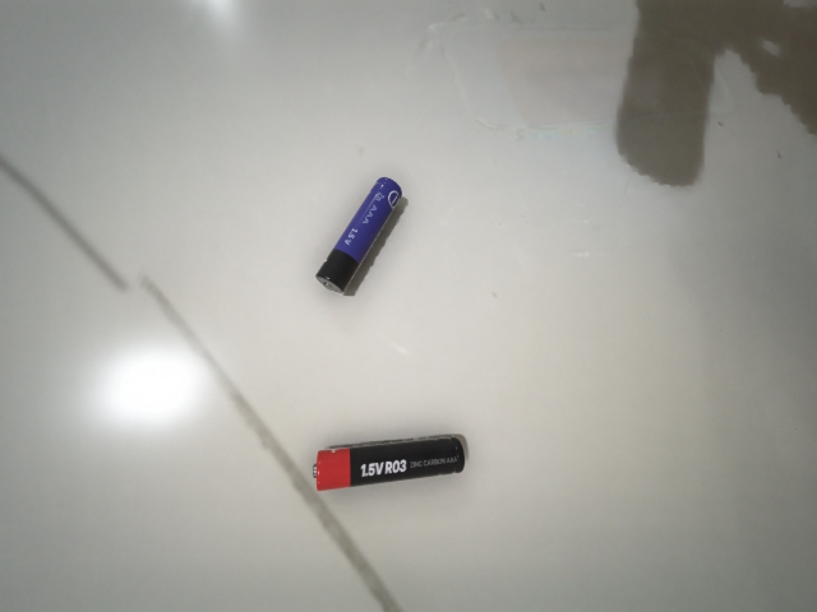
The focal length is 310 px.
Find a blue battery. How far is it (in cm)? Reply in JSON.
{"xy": [337, 273], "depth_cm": 9.4}
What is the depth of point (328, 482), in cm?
8.2
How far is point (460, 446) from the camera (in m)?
0.092
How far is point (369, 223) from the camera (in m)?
0.100
